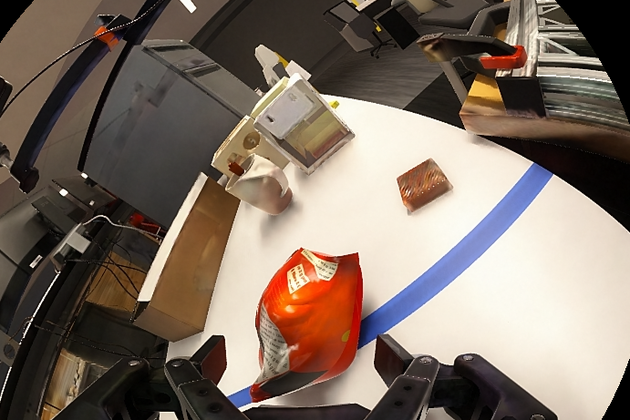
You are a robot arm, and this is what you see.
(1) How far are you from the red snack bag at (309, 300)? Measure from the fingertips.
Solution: 0.037 m
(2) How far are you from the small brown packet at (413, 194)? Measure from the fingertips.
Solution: 0.170 m
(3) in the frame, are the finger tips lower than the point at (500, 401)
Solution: no
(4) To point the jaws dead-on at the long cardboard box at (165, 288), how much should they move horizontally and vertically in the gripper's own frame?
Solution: 0.251 m to the left and 0.023 m down
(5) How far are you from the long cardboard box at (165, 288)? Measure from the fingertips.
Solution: 0.376 m
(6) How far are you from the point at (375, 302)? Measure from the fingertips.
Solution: 0.094 m
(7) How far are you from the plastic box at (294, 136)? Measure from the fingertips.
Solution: 0.349 m
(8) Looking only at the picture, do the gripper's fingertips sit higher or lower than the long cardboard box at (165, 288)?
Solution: lower
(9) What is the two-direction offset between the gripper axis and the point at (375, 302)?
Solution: 0.068 m to the right and 0.010 m up
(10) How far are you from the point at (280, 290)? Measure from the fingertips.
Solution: 0.054 m
